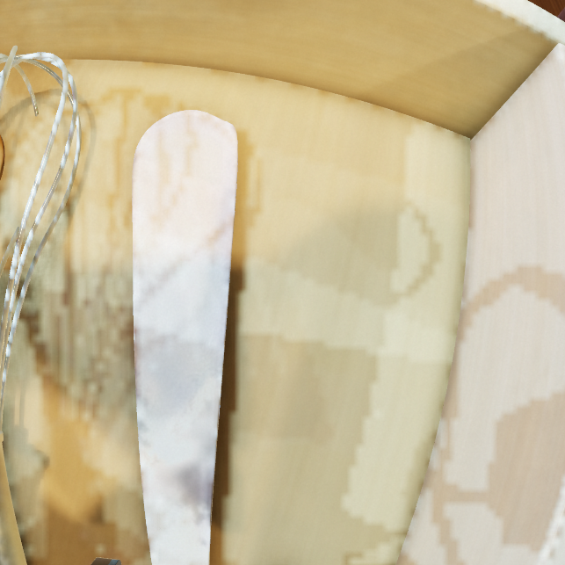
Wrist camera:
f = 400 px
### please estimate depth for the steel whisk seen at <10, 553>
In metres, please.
0.083m

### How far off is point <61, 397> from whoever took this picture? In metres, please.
0.116m

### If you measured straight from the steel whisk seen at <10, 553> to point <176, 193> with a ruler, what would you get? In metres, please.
0.135m

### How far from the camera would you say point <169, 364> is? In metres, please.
0.118m

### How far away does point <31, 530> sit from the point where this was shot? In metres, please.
0.103m

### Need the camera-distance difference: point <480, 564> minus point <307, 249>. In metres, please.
-0.061m

